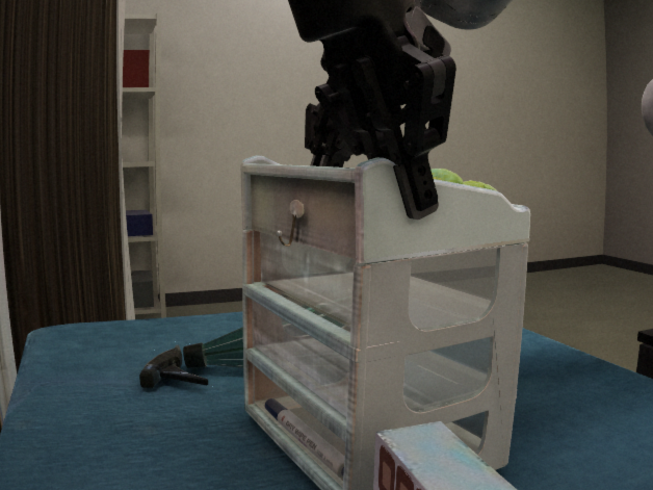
Relative to the camera, pixel <142, 321> sits at a depth of 0.931 metres.
Depth-wise, of pixel <247, 214> and the white drawer organizer near <368, 326>, the nearer is the white drawer organizer near <368, 326>.
Between pixel <395, 471> and pixel <534, 442>, the lens is nearest to pixel <395, 471>.
